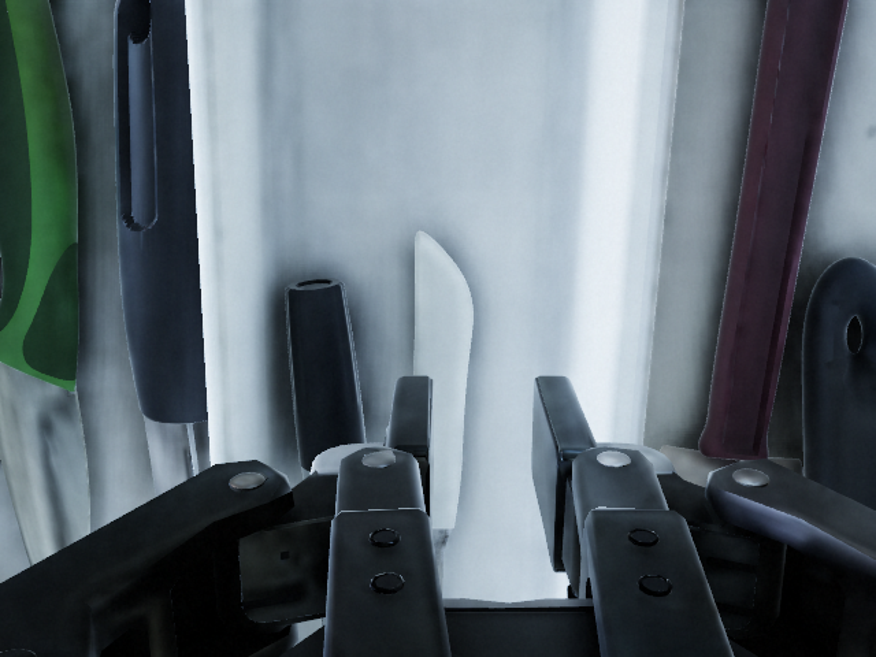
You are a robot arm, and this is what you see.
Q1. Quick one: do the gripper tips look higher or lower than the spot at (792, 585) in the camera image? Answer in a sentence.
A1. In the camera image, the gripper tips appear higher than the spot at (792, 585).

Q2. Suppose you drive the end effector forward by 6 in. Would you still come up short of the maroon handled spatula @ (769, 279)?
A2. no

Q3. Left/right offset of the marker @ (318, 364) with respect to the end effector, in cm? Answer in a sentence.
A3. The side-to-side move that centers the gripper on the marker @ (318, 364) is 4.0 cm to the left.

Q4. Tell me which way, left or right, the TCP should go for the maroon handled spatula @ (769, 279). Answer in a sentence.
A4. The lateral correction needed for the maroon handled spatula @ (769, 279) is to the right.

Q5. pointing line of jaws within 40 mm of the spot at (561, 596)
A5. no

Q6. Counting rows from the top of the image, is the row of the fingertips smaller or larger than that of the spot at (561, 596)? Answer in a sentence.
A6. The row number is smaller for the fingertips.

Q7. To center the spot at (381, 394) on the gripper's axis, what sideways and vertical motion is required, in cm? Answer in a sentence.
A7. To center the spot at (381, 394) on the tool axis, the gripper moves 2.5 cm to the left and 2.2 cm down.

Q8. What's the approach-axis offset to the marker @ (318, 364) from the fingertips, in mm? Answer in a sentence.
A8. The forward offset of the marker @ (318, 364) from the gripper's fingertips along the gripper's pointing direction is 57 mm.

